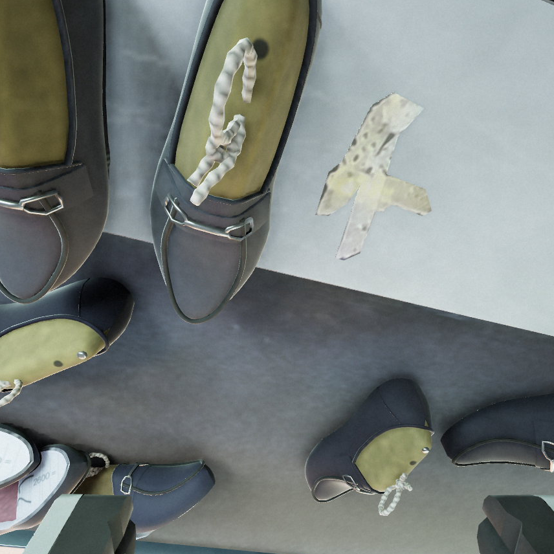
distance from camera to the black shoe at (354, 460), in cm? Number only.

45

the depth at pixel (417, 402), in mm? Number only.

419

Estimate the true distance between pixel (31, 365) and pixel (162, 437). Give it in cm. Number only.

26

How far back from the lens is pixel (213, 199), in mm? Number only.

184

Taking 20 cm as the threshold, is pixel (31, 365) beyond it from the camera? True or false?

True.

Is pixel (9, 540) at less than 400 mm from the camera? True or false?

False.

